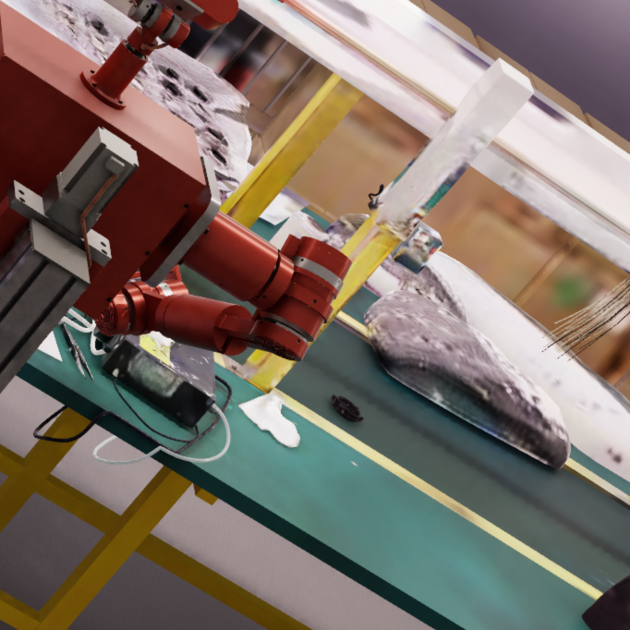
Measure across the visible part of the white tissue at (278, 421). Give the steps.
True span ≈ 9.5 cm
Edge pixels: (255, 398), (299, 442)
Span in the image = √((299 − 255)² + (442 − 398)²) = 62 px
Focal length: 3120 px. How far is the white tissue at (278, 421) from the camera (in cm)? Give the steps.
Depth = focal length × true span / span in the image = 3120 × 9.5 / 62 = 478.1 cm
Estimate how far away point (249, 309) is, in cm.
498.0
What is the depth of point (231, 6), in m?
3.784
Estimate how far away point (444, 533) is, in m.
4.747
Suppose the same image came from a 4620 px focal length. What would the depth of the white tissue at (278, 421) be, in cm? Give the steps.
Depth = focal length × true span / span in the image = 4620 × 9.5 / 62 = 707.9 cm
